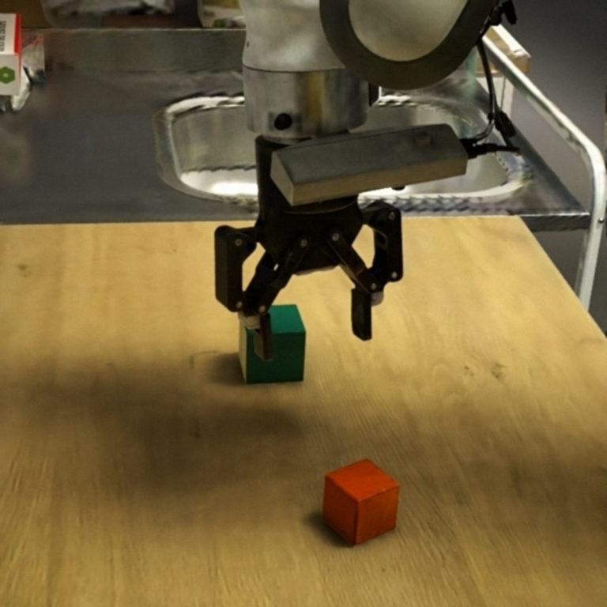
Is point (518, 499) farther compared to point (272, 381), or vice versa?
point (272, 381)

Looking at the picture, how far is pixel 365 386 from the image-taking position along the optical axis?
43.03 inches

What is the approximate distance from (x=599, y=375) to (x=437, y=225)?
13.10 inches

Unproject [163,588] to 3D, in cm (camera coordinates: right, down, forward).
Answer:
(-9.4, 19.0, 85.1)

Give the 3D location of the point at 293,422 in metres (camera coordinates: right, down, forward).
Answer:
(-0.008, 0.097, 1.038)

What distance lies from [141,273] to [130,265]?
2.0 centimetres

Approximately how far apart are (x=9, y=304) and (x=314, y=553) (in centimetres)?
45.2

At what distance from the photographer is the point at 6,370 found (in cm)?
109.1

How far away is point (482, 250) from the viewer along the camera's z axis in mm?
1348

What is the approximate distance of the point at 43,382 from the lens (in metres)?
1.077

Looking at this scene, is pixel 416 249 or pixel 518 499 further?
pixel 416 249

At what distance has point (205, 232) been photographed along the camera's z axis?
1359 mm

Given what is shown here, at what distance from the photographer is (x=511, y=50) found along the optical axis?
2008 millimetres

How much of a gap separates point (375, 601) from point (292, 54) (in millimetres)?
370

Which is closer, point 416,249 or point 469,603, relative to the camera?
point 469,603

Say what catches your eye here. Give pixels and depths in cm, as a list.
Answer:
- orange block [352, 510]: 88.7 cm

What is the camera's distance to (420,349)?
1.153 metres

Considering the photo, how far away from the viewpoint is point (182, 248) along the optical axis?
1.322 m
